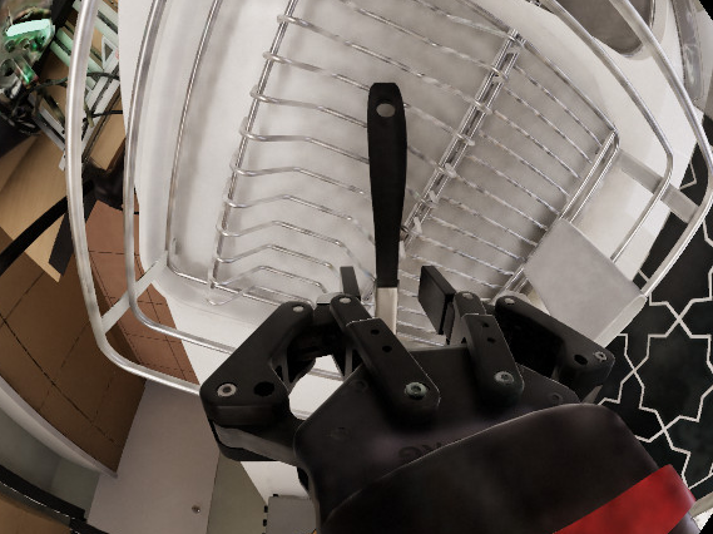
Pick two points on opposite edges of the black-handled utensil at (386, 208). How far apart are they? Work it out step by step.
True span ≈ 1.9 cm
Endpoints: (372, 208), (403, 208)
Apparent span = 403 - 372 = 31 px
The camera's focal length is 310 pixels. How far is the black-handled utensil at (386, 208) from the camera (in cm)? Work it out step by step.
Distance from the camera = focal length × true span / apparent span = 310 × 1.9 / 31 = 19.0 cm
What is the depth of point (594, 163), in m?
0.195
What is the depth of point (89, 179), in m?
0.425
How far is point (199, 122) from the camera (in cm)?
20.8
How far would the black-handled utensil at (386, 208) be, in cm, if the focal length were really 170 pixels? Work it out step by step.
Distance from the camera = focal length × true span / apparent span = 170 × 1.9 / 31 = 10.4 cm
